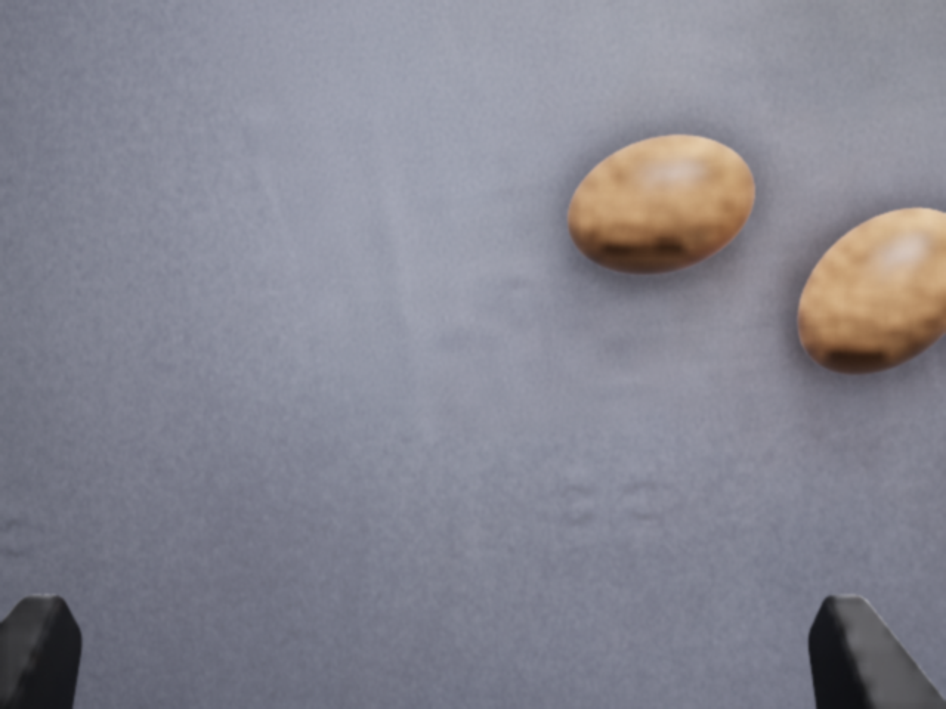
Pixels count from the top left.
What about the brown egg near (893,275), within 500 mm of the jaw tips? True or false?
Answer:
true
What's the sideways correction so the jaws line up with the surface at (98,118) in millimetres?
Answer:
left 134 mm
How far away from the viewer does the surface at (98,118) sit in millimetres?
Answer:
376 mm
how far is the surface at (930,77) in front of gripper along the direction its pointing
In millimetres, please.
Answer:
243 mm
